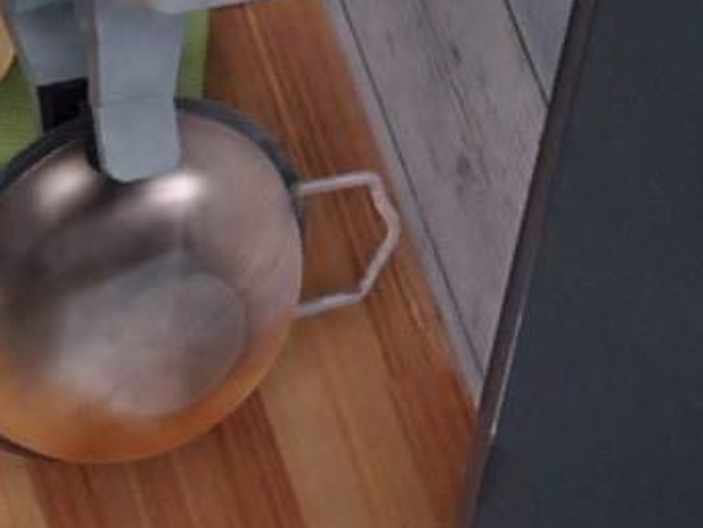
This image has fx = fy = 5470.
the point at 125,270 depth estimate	124 centimetres
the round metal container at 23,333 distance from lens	124 centimetres
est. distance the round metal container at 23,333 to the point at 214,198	5 centimetres
